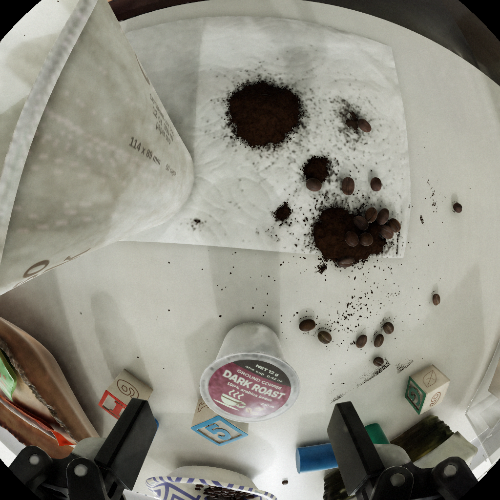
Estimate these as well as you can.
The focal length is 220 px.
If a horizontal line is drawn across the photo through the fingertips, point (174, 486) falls below it.
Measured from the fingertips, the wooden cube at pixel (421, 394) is 163 millimeters away.
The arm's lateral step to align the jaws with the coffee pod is 3 millimeters right.
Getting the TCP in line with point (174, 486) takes 91 millimeters left and 235 millimeters down.
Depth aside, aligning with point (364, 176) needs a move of 76 millimeters right and 111 millimeters up.
